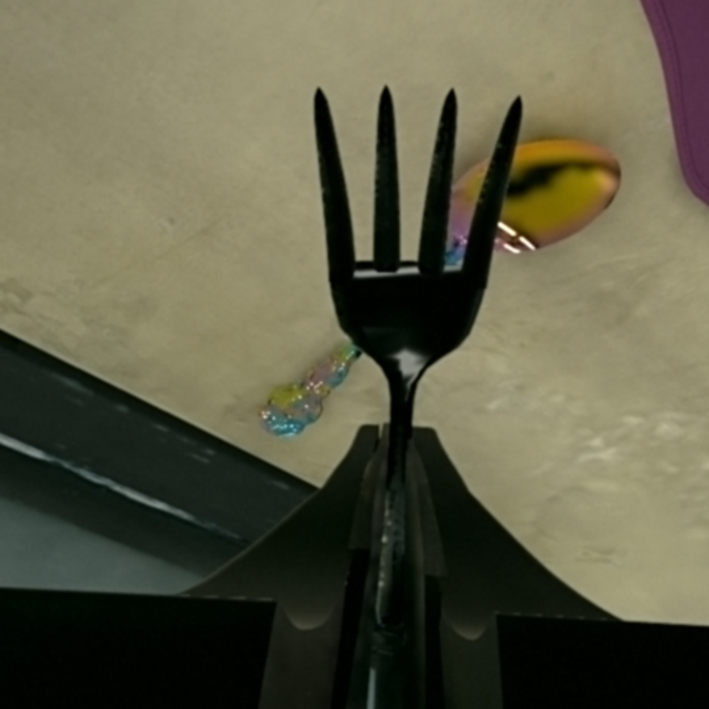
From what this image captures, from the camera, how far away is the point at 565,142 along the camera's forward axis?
20.6 cm

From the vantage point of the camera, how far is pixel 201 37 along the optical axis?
215 millimetres

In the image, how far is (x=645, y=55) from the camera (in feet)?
0.68

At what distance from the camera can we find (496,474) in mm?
367

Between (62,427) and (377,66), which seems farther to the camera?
(62,427)

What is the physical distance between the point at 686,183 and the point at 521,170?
0.06 meters

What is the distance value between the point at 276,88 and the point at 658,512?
293 millimetres

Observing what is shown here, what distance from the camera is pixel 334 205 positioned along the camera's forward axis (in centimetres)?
9.7

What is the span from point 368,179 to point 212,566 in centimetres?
29.0

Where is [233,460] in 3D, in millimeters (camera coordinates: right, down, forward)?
(-60, 52, 371)

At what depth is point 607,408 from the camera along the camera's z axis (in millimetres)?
324

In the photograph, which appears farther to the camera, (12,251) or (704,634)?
(12,251)

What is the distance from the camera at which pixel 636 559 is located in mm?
420

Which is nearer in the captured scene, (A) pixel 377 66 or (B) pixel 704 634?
(B) pixel 704 634

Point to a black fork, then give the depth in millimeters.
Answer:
(390, 303), 116 millimeters

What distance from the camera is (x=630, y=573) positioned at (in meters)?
0.43

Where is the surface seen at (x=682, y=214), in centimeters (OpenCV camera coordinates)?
(11.2, -4.8, 24.5)

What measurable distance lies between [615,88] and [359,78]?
7.7 centimetres
